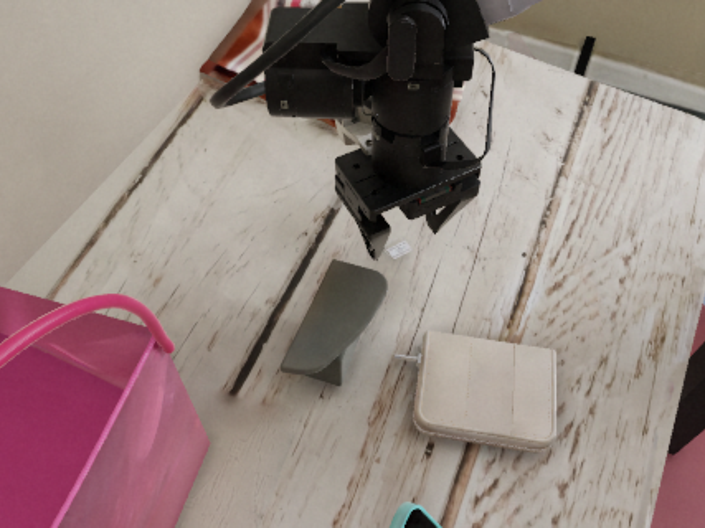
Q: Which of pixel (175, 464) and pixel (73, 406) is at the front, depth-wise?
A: pixel (175, 464)
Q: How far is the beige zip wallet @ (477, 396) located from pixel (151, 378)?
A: approx. 27.0 cm
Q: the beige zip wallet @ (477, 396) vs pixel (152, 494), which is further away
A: the beige zip wallet @ (477, 396)
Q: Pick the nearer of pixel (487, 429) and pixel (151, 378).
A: pixel (151, 378)
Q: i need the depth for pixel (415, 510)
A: approx. 48.1 cm
